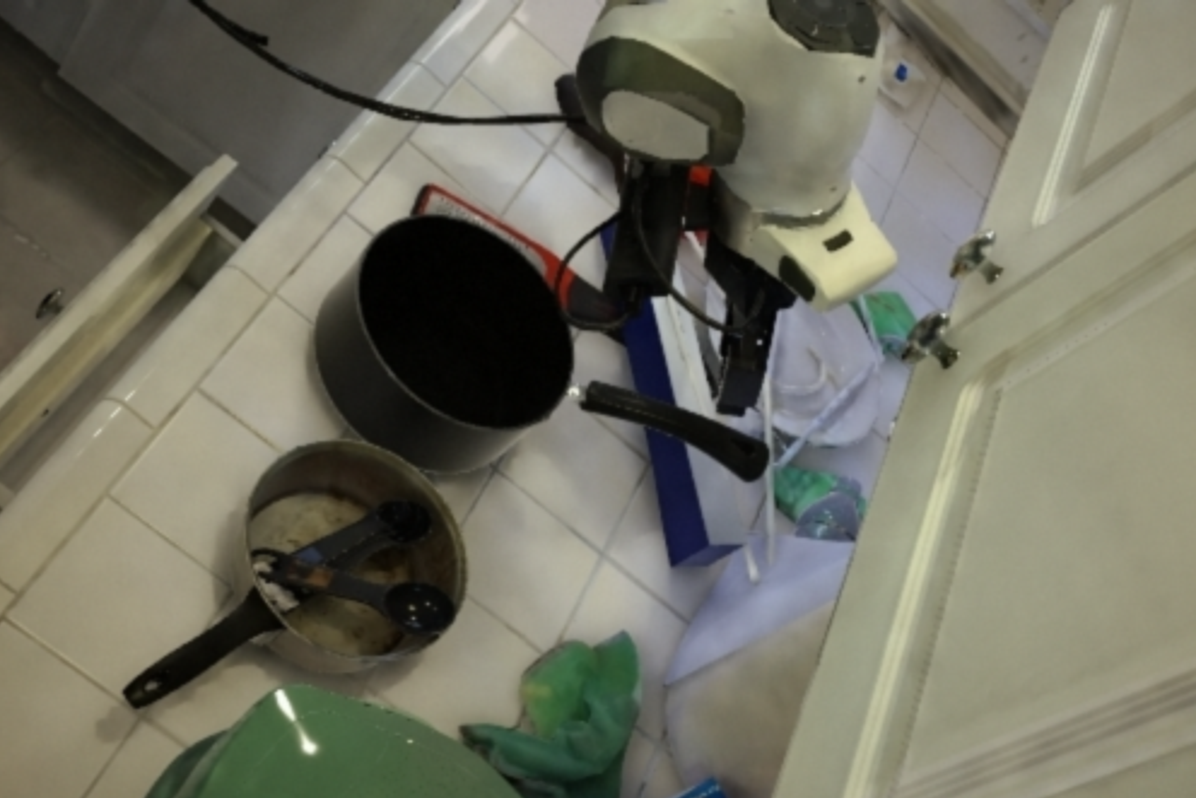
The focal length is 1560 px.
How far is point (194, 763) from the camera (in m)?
0.87
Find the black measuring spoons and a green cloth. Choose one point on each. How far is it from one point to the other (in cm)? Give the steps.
Black measuring spoons: at (319, 567), depth ≈ 105.5 cm
Green cloth: at (582, 782), depth ≈ 111.4 cm
Offset in the image plane ≈ 23.6 cm
Depth offset = 111.4 − 105.5 = 5.9 cm
Distance = √(offset in the image plane² + depth offset²) = √(23.6² + 5.9²) = 24.3 cm
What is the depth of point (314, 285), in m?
1.20
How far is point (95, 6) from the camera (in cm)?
205.3
